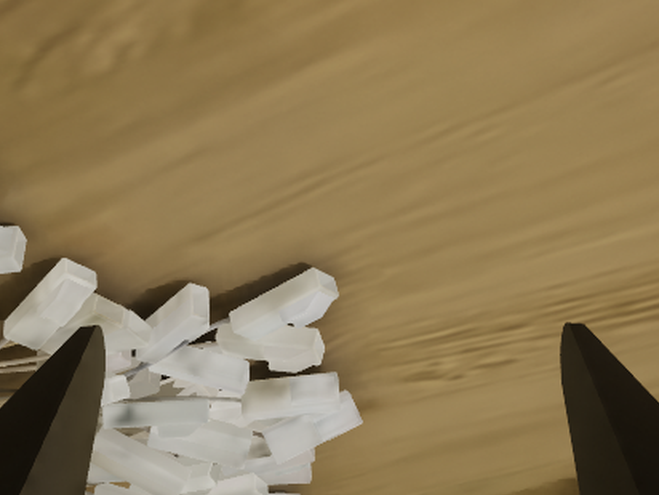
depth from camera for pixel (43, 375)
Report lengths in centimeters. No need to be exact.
11 cm.
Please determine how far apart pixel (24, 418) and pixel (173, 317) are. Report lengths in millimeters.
174 mm.
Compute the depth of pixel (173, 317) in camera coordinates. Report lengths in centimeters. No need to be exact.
28 cm.
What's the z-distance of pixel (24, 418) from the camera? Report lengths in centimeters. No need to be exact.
10 cm.
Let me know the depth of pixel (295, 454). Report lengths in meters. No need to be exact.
0.31 m.
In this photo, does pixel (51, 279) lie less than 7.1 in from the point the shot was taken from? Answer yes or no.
No.
